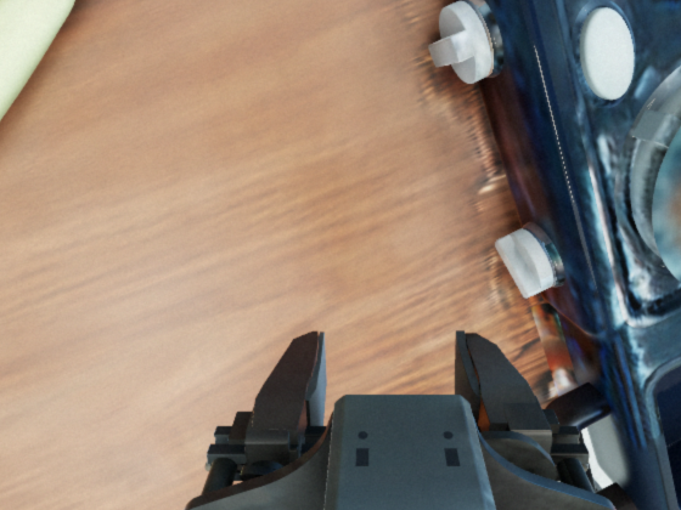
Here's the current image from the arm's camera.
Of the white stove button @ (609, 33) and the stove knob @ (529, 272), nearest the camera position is the white stove button.
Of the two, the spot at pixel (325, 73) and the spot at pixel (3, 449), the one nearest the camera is the spot at pixel (325, 73).
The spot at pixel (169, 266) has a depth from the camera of 21.1 centimetres.
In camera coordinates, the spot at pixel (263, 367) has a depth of 23.4 centimetres.
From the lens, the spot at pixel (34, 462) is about 23.2 centimetres away.
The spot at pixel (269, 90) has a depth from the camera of 19.4 centimetres.
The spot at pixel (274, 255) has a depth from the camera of 21.7 centimetres.
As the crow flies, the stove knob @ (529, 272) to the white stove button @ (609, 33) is 9.4 centimetres.
